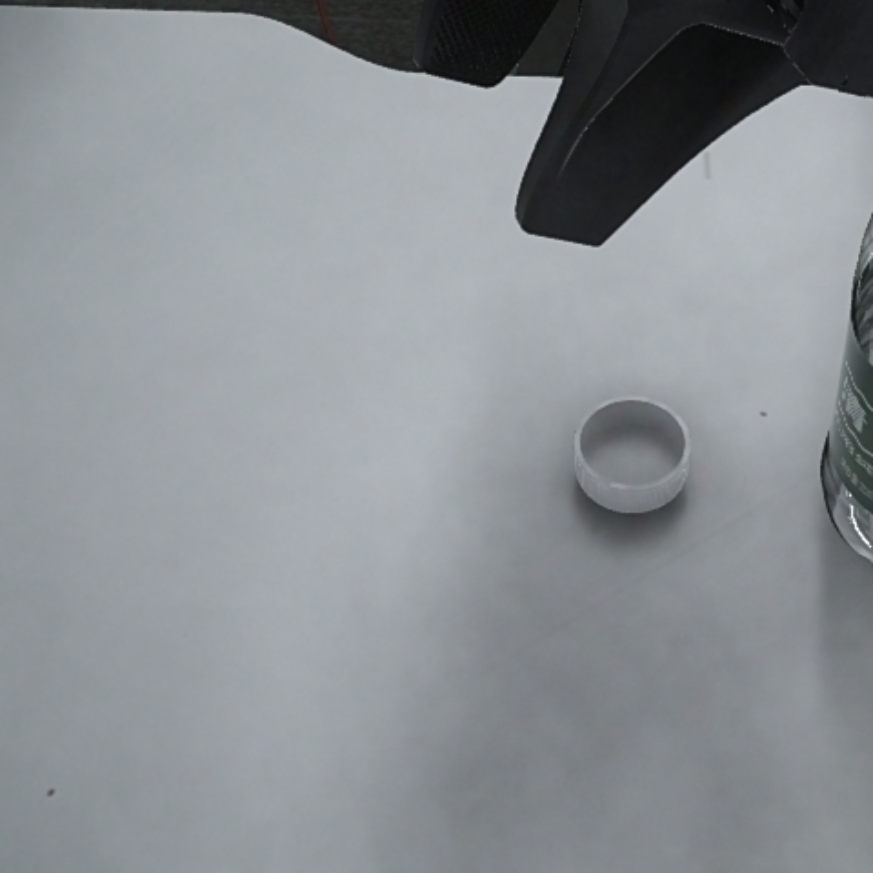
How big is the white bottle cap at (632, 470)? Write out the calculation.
Actual size ≈ 3.3 cm
Edge pixels: (632, 396), (632, 512)
Size in pixels = 512 - 396 = 116 px
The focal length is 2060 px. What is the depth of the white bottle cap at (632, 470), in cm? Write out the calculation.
Distance = focal length * actual size / size in pixels = 2060 * 3.3 / 116 = 58.6 cm
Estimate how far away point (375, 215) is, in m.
0.618
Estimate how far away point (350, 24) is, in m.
1.734
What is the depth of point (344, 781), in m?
0.507
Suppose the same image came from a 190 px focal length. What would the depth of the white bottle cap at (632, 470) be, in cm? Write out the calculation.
Distance = focal length * actual size / size in pixels = 190 * 3.3 / 116 = 5.4 cm
